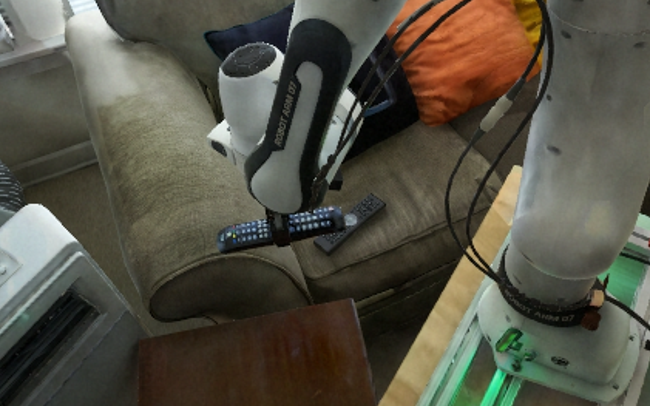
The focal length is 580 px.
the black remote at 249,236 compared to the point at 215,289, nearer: black remote at 249,236
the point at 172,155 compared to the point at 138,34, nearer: point at 172,155
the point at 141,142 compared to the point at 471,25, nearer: point at 141,142
